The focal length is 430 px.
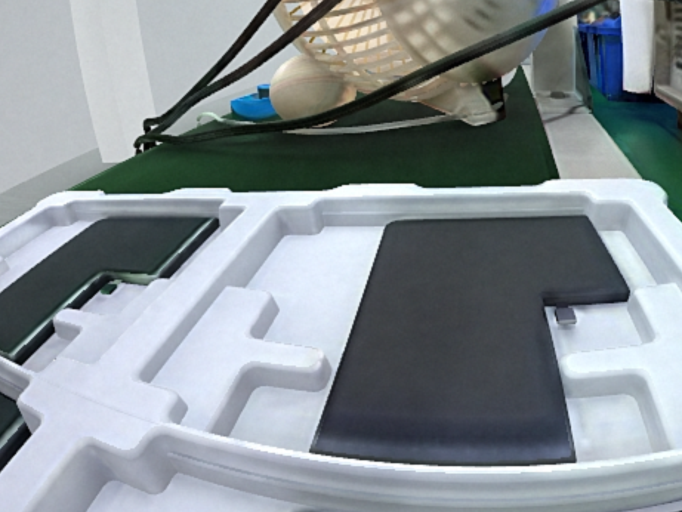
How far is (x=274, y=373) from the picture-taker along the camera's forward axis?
86 mm

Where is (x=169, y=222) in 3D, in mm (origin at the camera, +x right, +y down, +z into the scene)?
(-68, -12, 162)

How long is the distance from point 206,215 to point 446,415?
124mm

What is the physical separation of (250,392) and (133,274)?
67 millimetres

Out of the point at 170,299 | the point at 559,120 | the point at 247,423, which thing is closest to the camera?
the point at 247,423

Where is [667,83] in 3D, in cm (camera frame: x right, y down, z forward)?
(21.7, -10.6, 21.1)

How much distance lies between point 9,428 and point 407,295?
3.91 inches

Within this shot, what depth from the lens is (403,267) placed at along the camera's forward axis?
0.114 m

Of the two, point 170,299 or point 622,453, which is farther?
point 170,299

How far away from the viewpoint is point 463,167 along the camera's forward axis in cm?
19.3

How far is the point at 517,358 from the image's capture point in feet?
0.257

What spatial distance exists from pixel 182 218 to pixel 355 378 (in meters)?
0.112

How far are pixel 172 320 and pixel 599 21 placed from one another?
17.40 inches

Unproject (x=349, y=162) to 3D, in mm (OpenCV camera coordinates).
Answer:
(5, -49, 222)

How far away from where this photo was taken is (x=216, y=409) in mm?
76

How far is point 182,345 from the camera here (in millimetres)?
93

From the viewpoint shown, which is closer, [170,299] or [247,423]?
[247,423]

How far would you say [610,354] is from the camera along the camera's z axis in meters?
0.071

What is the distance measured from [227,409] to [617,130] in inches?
10.49

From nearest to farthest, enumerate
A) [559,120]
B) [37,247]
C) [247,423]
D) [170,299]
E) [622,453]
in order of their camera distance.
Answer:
[622,453], [247,423], [170,299], [37,247], [559,120]

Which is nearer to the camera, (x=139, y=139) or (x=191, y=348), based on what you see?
(x=191, y=348)

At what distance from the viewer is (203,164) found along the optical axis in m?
0.257

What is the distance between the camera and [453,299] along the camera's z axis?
0.098 metres
